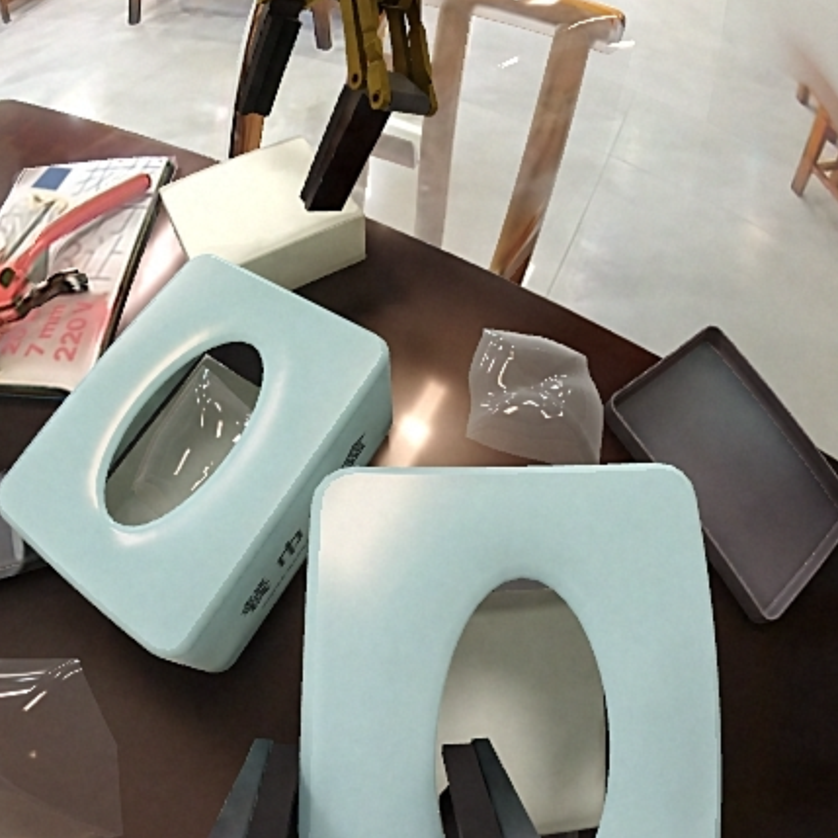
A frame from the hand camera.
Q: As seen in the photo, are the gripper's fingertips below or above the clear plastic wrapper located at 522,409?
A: Below
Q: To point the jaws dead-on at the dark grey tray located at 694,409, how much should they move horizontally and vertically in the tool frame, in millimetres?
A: 190 millimetres to the right and 91 millimetres up
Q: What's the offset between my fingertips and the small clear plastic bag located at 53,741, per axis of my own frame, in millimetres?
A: 146 millimetres to the left, 64 millimetres down and 84 millimetres forward
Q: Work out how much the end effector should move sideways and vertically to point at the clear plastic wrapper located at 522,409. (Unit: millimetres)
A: 79 millimetres to the right and 93 millimetres up
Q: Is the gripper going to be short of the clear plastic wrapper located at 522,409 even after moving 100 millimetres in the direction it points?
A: Yes
